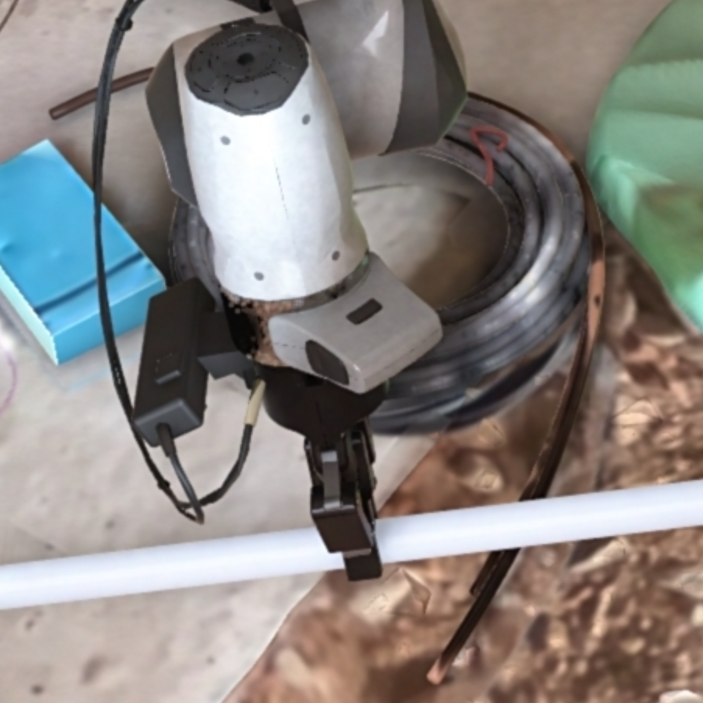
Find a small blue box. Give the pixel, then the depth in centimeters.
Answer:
(13,219), 197.5 centimeters

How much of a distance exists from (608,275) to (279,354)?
44.6 cm

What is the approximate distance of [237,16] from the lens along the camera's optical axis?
2.135 m

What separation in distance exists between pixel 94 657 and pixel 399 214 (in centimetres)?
41.3

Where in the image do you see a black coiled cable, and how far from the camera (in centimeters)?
(480,337), 189.9 centimeters

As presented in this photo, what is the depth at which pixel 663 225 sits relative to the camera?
196.3 cm

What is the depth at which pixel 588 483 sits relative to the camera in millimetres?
1863

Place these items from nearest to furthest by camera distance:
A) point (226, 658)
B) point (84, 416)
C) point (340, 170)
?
point (340, 170) → point (226, 658) → point (84, 416)

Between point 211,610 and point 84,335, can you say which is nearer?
point 211,610

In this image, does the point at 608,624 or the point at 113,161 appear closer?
the point at 608,624

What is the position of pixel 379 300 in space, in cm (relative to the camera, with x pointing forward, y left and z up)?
(156.2, -1.6, 2.9)

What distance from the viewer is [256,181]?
1.507 meters

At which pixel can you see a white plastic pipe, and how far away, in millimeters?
(613, 521), 1675 millimeters

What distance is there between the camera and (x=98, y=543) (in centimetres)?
184.4

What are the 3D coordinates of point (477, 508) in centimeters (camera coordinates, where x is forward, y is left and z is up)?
(169.4, -7.6, -9.5)

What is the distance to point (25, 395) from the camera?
1.923 meters

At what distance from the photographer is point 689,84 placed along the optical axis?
203.2cm

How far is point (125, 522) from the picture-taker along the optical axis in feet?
6.079

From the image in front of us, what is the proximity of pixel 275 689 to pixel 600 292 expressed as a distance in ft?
1.189

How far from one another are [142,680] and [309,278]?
35.6cm
